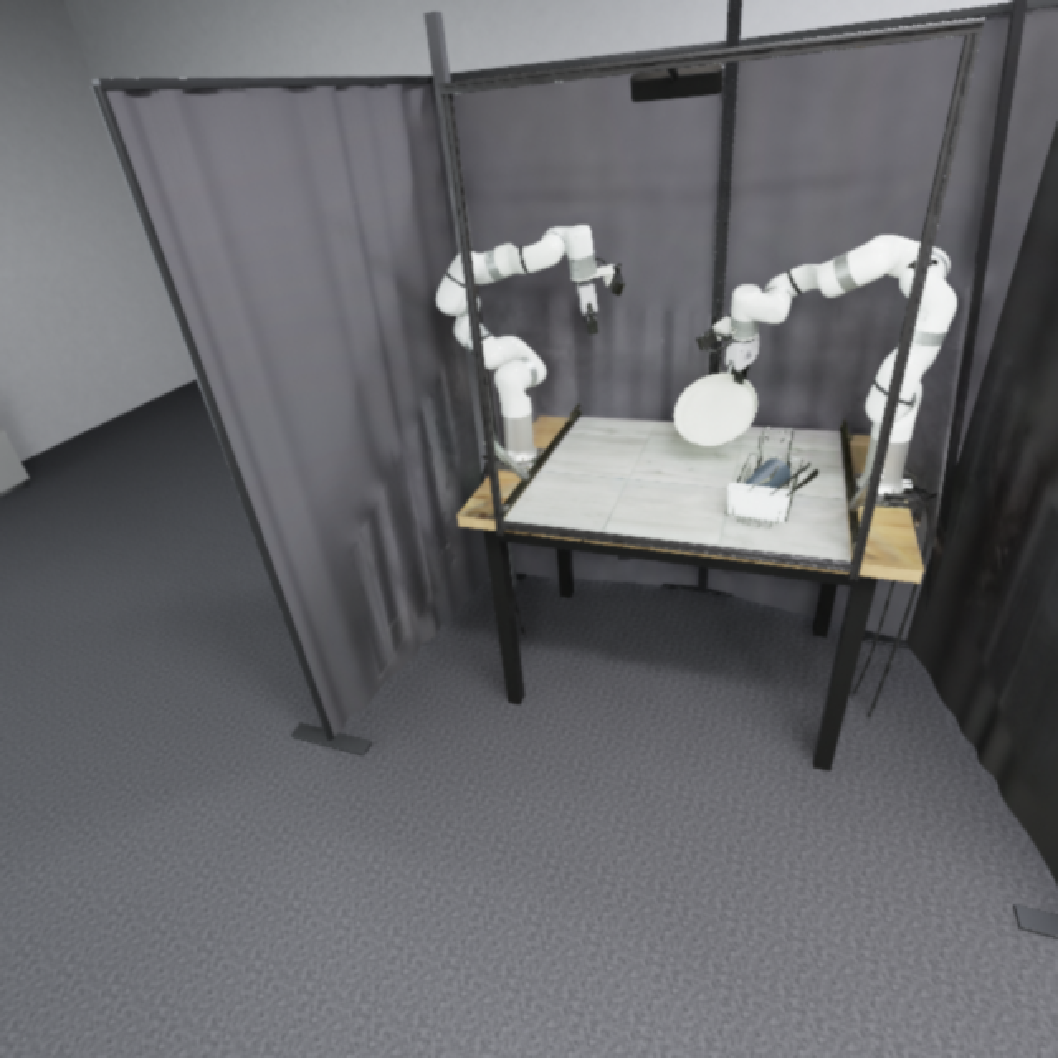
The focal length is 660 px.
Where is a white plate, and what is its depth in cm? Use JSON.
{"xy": [726, 415], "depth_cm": 201.4}
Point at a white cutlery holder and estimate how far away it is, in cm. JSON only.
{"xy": [776, 503], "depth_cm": 171.4}
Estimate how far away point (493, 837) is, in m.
1.93
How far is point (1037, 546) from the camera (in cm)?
171.0
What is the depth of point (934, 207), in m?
1.17
